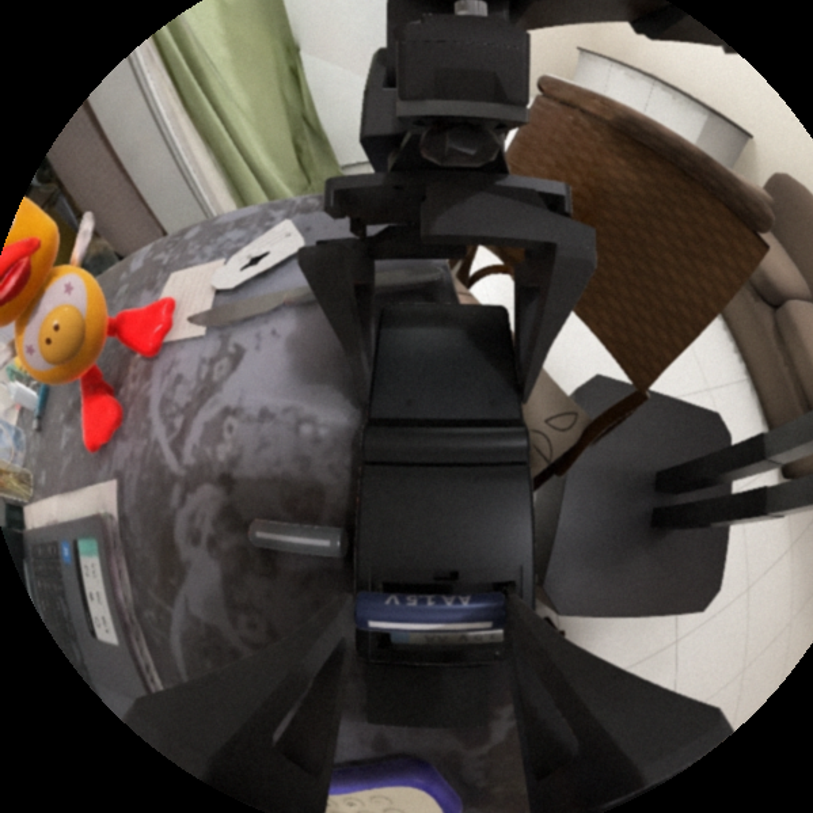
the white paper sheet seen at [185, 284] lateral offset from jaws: Left: 22.1 cm.
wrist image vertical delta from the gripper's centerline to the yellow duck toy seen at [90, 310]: Up: 11.8 cm.
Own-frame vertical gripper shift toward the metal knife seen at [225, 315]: Up.
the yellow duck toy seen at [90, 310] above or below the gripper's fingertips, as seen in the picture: Above.
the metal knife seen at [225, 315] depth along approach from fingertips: 12.1 cm.
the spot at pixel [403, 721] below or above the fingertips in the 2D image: Below.
